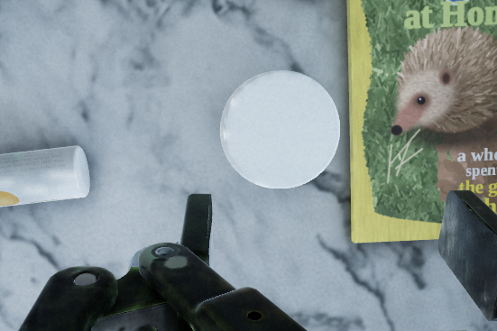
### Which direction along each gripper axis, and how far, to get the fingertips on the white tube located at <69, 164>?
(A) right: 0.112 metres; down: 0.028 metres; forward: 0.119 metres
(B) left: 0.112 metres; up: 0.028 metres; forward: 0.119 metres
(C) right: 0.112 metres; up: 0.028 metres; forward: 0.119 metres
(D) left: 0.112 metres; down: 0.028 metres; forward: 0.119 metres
(D)

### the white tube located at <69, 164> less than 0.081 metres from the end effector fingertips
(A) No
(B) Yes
(A)

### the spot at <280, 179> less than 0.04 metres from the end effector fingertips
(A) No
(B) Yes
(A)

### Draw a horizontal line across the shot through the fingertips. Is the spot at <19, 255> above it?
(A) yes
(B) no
(B)

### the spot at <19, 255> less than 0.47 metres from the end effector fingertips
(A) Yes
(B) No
(A)

